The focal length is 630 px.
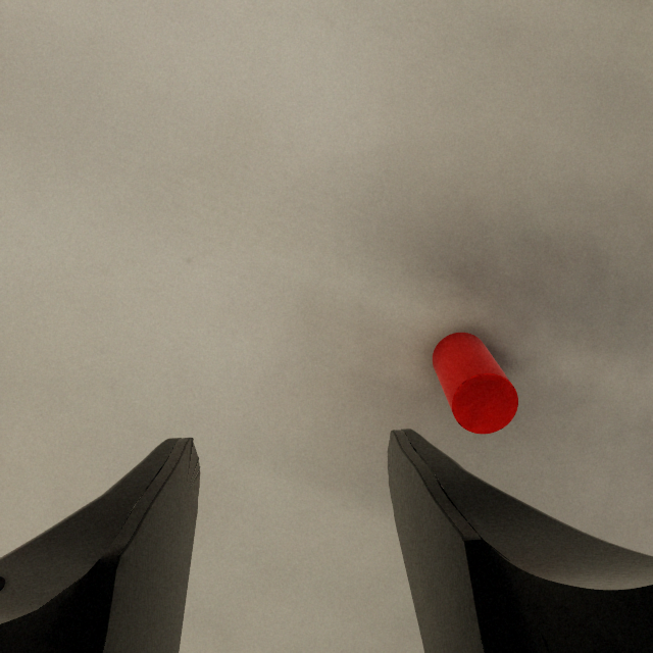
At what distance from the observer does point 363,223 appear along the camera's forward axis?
26.7 centimetres

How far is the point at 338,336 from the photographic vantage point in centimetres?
28.2

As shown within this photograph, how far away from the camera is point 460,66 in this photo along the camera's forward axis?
0.249m

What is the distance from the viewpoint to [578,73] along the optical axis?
24.9 centimetres

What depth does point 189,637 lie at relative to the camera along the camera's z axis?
13.02 inches

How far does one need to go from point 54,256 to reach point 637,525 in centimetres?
29.8

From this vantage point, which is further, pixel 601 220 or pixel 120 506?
pixel 601 220

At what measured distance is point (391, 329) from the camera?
28.0 cm

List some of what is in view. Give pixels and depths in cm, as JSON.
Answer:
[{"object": "red block", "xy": [473, 367], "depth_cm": 23.8}]

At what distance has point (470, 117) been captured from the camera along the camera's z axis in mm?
254

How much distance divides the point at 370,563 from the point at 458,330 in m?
0.127

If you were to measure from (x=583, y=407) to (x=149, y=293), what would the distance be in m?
0.202

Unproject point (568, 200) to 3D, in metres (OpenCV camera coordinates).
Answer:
(0.100, -0.052, 0.263)

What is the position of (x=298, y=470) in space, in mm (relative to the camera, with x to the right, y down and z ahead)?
(-13, 69, 301)

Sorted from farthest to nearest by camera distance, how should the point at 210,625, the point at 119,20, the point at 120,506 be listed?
the point at 210,625 → the point at 119,20 → the point at 120,506

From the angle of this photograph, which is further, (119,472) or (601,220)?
(119,472)

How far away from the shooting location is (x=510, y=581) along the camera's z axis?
76 millimetres

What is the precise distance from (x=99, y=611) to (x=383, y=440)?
22.4cm
